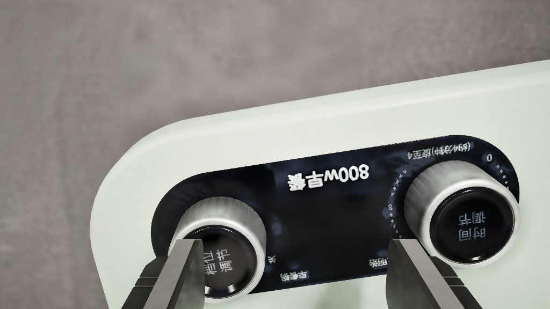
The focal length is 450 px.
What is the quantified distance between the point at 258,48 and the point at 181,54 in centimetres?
3.5

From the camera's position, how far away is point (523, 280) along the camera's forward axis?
6.89 inches

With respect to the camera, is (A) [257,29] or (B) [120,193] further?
(A) [257,29]

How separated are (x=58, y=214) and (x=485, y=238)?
19.5cm

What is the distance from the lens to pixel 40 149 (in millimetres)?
216

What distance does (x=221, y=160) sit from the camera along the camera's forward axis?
160 mm

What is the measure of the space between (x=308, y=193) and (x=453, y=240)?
0.167 ft

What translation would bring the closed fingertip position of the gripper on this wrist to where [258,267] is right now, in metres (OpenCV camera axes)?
(-0.012, 0.003, 0.020)

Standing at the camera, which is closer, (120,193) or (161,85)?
(120,193)

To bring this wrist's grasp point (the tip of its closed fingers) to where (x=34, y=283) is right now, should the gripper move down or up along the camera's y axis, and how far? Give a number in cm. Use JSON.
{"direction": "down", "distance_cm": 3.4}

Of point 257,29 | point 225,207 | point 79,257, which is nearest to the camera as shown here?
point 225,207

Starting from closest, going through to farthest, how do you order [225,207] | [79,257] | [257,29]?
[225,207], [257,29], [79,257]

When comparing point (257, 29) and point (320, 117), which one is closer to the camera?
point (320, 117)

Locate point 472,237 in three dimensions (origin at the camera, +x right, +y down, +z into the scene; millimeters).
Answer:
(65, 27, 148)

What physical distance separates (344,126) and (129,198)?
0.267ft

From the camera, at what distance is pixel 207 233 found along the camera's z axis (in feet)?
0.484

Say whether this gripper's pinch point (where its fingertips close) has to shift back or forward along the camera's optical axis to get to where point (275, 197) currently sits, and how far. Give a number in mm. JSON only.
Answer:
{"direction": "forward", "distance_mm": 33}

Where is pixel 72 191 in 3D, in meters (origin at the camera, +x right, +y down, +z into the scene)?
(-0.100, 0.018, 0.223)

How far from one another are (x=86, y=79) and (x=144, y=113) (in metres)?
0.030

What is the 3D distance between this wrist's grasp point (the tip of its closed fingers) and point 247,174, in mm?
44

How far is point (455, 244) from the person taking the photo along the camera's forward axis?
14.8 centimetres

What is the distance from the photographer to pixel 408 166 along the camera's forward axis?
6.33 inches

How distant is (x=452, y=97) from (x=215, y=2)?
0.109 metres

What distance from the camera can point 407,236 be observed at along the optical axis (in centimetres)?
16.9

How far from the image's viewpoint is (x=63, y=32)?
0.202 m

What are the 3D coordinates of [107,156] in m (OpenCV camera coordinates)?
(-0.081, 0.001, 0.218)

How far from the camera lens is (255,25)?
0.202 metres
